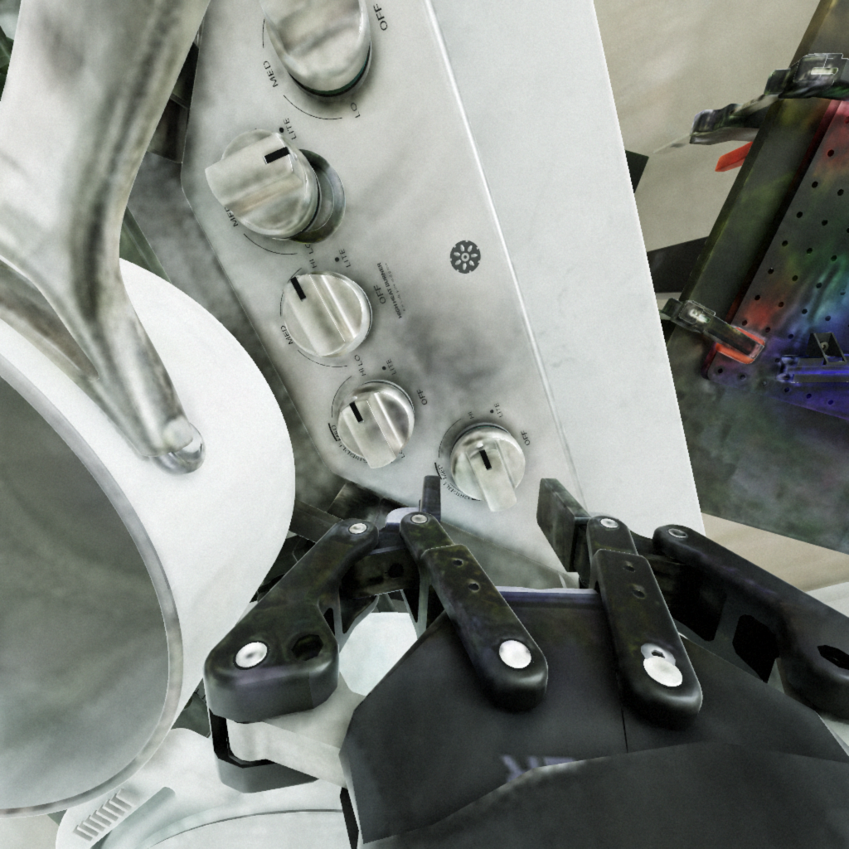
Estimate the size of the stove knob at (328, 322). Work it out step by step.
Physical span ≈ 4.2 cm
Edge pixels: (315, 271), (337, 357)
Apparent span = √((337 - 315)² + (357 - 271)²) = 89 px
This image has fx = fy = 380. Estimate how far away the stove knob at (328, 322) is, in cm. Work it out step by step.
Depth = focal length · physical span / apparent span = 380 · 4.2 / 89 = 17.9 cm
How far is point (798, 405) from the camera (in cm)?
41.2
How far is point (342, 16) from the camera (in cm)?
15.3
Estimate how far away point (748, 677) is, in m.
0.072
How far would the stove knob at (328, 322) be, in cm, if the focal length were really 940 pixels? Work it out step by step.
Depth = focal length · physical span / apparent span = 940 · 4.2 / 89 = 44.4 cm
